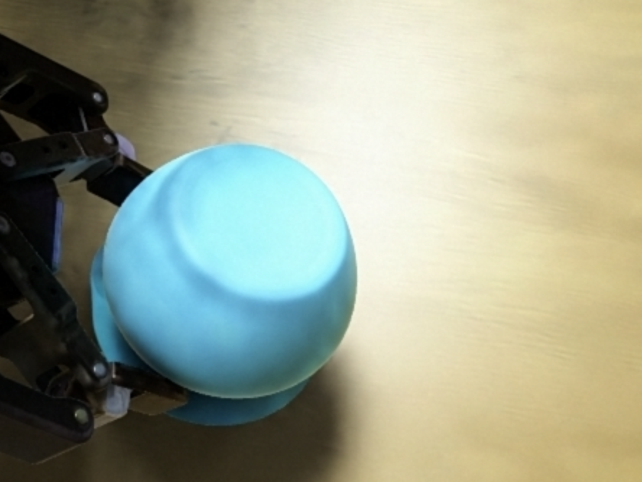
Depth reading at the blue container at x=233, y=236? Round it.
Its depth is about 29 cm.
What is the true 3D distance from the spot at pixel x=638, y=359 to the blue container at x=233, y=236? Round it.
approx 22 cm
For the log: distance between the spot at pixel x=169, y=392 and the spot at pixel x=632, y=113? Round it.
I get 29 cm.
